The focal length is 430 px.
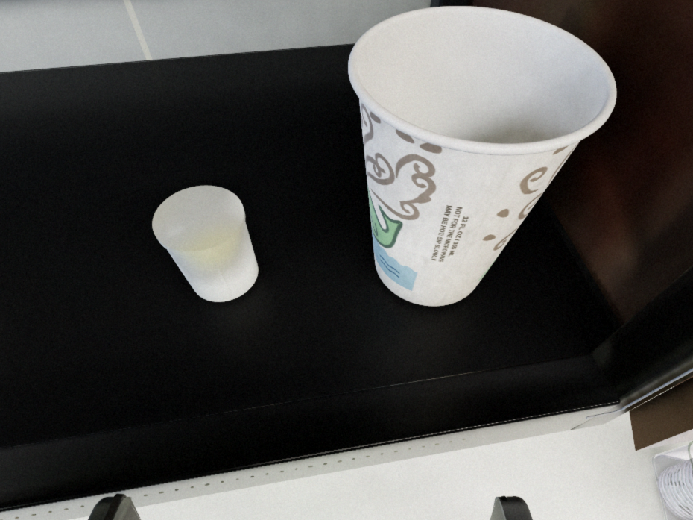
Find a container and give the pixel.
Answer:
(682,471)

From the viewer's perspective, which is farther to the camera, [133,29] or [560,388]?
[133,29]

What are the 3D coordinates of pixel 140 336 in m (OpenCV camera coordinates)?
(-0.104, 0.039, 0.214)

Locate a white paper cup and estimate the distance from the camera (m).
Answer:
[477,140], 0.209 m

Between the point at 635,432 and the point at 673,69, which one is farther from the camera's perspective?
the point at 635,432

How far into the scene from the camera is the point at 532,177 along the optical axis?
0.460 feet

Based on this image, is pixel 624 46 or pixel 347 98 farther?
pixel 347 98

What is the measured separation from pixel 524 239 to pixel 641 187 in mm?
65

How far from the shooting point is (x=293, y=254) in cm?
24.4

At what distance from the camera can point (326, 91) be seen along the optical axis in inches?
13.25

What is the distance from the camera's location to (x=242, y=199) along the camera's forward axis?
26.9 centimetres

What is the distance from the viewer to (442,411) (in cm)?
19.0

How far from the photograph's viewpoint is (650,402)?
223 millimetres

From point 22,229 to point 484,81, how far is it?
0.882ft

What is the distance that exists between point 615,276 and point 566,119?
104mm

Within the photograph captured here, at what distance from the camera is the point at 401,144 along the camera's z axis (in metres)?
0.138

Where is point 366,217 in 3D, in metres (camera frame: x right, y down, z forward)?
(0.012, -0.026, 0.261)

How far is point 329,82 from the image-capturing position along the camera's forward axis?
344 mm

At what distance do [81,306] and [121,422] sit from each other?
0.232ft
